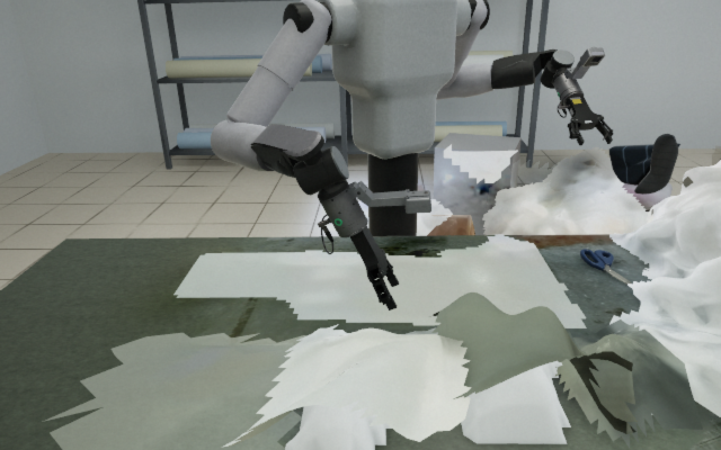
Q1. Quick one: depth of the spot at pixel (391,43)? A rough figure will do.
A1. 117 centimetres.

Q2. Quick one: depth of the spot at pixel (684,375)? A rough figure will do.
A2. 79 centimetres.

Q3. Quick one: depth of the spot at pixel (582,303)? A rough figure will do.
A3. 105 centimetres.

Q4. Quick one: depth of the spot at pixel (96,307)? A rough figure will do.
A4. 107 centimetres.

